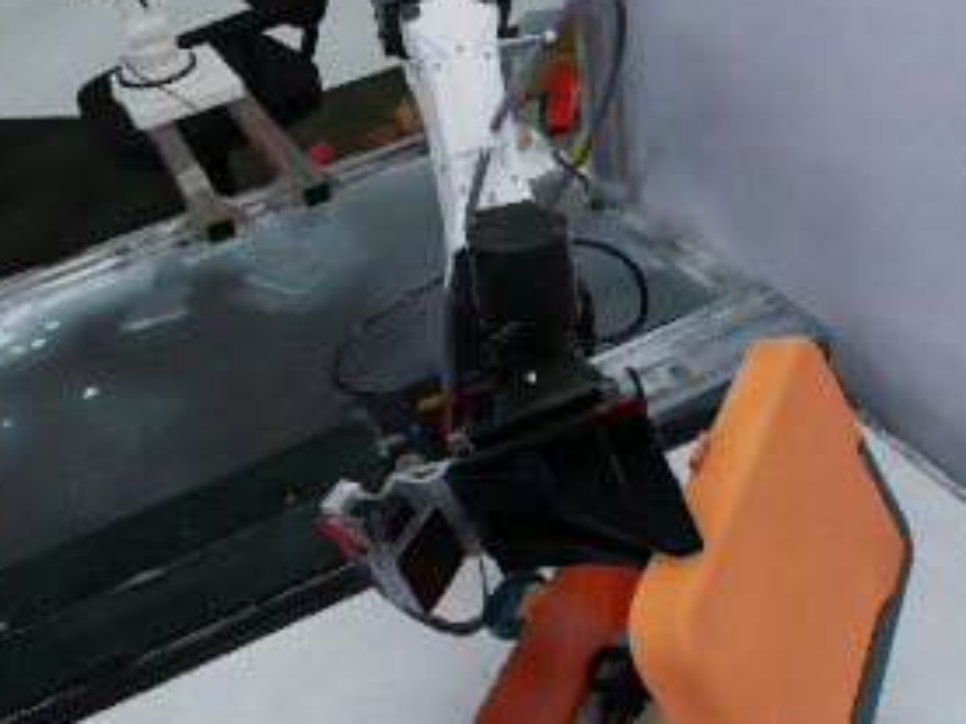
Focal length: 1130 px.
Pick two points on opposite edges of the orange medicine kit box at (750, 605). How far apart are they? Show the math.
True span: about 22.9 cm
Opposite edges: (486, 605), (903, 605)
Span in the image = 903 - 486 = 417 px
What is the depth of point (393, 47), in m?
0.82
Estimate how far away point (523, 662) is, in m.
0.64
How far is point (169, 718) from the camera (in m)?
0.78
